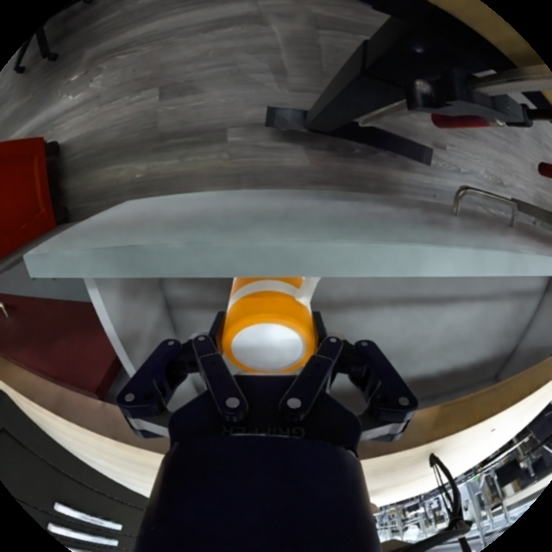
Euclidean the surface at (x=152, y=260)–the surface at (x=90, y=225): 9.6 cm
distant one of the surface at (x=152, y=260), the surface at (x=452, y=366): the surface at (x=452, y=366)
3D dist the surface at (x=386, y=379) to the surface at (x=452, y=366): 36.9 cm
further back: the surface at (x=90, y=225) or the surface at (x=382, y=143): the surface at (x=382, y=143)
